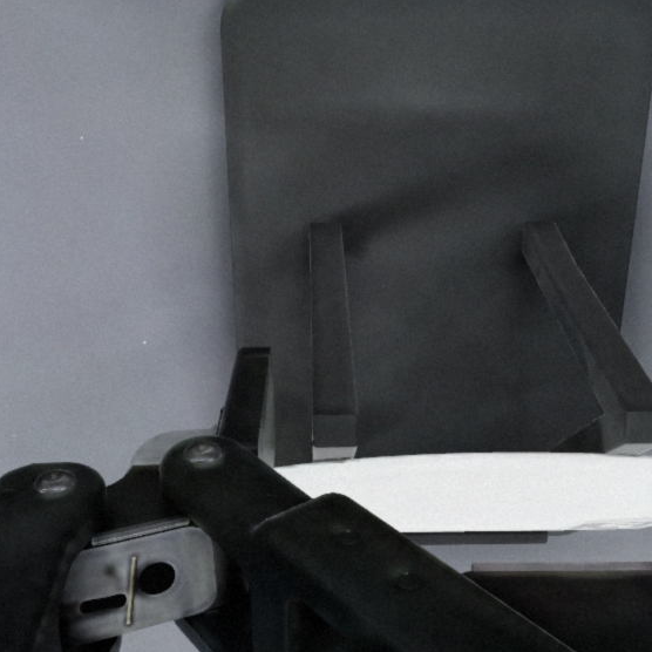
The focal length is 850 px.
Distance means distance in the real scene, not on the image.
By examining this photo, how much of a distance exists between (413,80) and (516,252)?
51mm

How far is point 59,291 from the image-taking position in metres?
0.224

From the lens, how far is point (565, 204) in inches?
8.37

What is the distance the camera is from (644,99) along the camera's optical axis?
203mm

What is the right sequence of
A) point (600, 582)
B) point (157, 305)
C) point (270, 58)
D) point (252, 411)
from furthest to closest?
1. point (157, 305)
2. point (270, 58)
3. point (252, 411)
4. point (600, 582)

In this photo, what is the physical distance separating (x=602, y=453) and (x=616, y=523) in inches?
2.85

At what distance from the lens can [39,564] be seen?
92 millimetres

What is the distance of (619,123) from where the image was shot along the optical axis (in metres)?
0.205

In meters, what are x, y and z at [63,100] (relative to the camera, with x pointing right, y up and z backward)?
(-0.063, 0.054, -0.206)

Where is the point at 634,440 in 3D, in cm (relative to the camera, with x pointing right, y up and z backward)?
(5.5, -2.0, -14.9)

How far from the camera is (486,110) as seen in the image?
0.204 meters

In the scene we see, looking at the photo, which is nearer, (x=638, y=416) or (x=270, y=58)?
(x=638, y=416)

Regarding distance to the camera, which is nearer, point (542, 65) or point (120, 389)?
point (542, 65)

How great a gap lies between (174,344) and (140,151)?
5.2 centimetres

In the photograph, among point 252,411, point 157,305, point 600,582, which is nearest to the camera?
point 600,582

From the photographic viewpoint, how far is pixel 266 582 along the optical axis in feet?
0.307

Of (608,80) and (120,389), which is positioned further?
(120,389)

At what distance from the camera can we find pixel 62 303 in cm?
22.5

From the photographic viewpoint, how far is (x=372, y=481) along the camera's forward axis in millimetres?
170

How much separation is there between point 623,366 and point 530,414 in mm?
77

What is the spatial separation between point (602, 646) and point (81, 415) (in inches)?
7.16

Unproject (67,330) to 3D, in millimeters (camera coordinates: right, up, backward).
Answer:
(-69, -1, -228)
